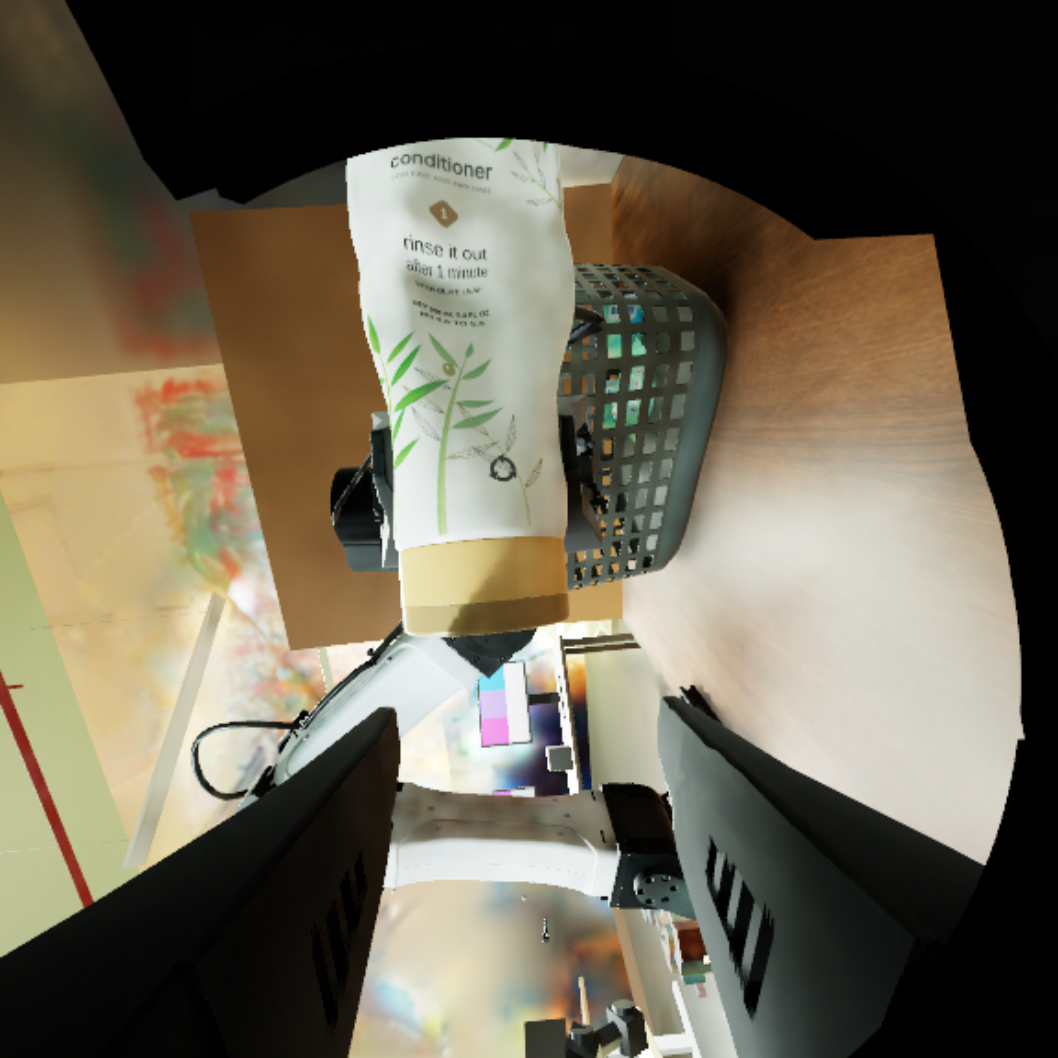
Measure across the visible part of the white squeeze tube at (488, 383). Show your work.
Actual span ≈ 4.7 cm
Edge pixels: (386, 396), (558, 375)
Span in pixels = √((558 − 386)² + (396 − 375)²) = 173 px
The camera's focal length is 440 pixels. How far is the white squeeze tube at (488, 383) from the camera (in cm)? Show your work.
Depth = focal length × actual span ÷ span in pixels = 440 × 4.7 ÷ 173 = 12.0 cm
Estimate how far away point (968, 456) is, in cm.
21.7
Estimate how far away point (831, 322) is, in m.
0.296
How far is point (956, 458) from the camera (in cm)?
22.3
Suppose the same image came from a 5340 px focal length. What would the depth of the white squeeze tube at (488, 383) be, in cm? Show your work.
Depth = focal length × actual span ÷ span in pixels = 5340 × 4.7 ÷ 173 = 145.1 cm
